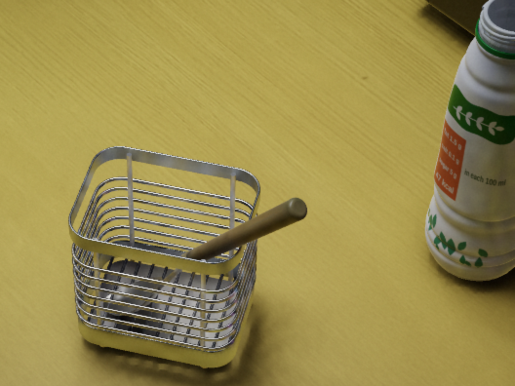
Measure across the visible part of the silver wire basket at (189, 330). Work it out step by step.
Actual size ≈ 11.8 cm
Edges: (142, 353), (180, 156)
Apparent size = √((180 - 142)² + (353 - 156)²) = 201 px
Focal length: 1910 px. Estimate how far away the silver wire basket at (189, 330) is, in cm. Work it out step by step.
Distance from the camera = focal length × actual size / apparent size = 1910 × 11.8 / 201 = 112.1 cm
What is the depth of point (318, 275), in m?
1.181
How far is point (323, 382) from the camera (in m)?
1.125
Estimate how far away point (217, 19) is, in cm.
134.0
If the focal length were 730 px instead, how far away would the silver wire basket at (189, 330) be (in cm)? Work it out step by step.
Distance from the camera = focal length × actual size / apparent size = 730 × 11.8 / 201 = 42.9 cm
